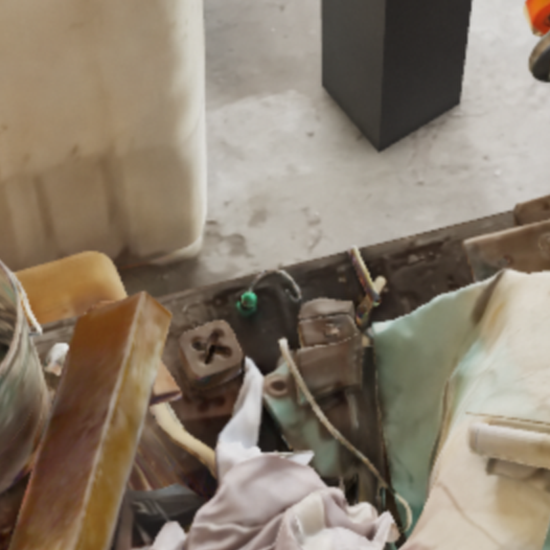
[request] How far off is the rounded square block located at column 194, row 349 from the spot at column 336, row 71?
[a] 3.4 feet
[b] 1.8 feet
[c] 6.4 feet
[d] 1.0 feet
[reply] a
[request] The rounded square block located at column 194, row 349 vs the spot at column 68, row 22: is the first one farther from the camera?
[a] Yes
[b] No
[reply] b
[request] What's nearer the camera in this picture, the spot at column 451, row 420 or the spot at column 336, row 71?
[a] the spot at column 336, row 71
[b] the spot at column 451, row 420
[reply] b
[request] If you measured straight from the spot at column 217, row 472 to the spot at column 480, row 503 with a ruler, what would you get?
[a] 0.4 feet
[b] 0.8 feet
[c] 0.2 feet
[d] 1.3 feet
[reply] b
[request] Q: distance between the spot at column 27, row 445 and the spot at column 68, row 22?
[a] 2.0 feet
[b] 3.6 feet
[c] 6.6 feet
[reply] a
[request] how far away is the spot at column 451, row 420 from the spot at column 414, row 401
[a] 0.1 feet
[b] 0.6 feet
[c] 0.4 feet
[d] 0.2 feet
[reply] c
